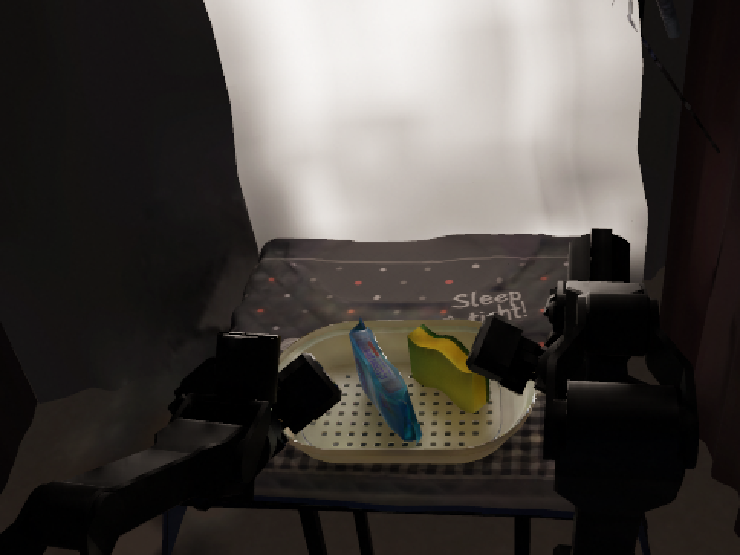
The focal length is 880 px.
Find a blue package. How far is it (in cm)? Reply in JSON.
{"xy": [399, 415], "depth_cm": 97.3}
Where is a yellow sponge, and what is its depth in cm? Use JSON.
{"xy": [447, 366], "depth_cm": 100.2}
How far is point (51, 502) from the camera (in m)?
0.53
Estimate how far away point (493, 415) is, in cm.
101.7
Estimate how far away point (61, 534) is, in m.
0.53
